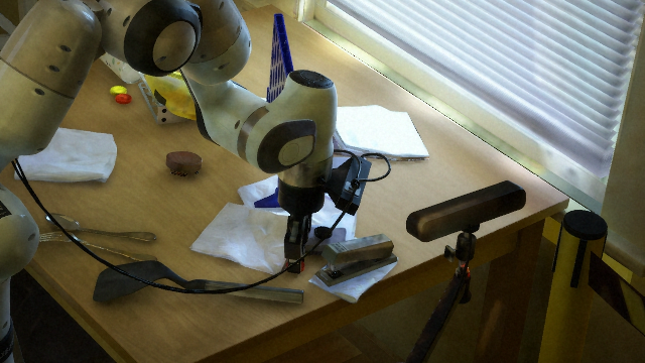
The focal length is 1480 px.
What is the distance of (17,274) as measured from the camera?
2784 millimetres

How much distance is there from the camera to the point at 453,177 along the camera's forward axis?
2.742 metres

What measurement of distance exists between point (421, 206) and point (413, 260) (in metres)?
0.169

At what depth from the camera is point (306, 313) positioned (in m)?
2.371

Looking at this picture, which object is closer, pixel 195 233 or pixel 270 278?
pixel 270 278

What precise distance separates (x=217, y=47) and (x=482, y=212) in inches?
17.16

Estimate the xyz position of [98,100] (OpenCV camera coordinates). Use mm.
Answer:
(-435, -157, 2874)

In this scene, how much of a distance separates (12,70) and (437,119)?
1.244 meters

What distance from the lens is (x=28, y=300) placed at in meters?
2.719

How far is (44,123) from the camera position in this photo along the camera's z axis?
1.854 m

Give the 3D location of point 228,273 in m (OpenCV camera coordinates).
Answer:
(-0.155, 0.152, 2.440)

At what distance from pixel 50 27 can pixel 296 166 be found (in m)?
0.589

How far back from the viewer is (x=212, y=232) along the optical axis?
2529 millimetres

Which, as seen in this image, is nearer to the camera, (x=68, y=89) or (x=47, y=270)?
(x=68, y=89)

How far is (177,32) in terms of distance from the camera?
6.127 feet

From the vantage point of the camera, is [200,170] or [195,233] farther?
[200,170]

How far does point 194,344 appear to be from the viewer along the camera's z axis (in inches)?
89.85
